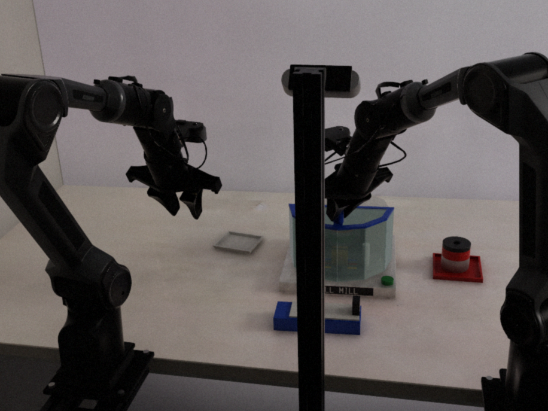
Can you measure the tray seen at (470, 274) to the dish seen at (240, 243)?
46.2 cm.

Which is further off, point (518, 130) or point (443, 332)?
Point (443, 332).

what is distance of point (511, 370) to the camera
87.0 cm.

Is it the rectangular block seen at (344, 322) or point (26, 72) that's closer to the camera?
The rectangular block seen at (344, 322).

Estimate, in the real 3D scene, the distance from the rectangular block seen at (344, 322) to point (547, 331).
36.5 cm.

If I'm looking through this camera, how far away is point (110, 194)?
168.4 cm.

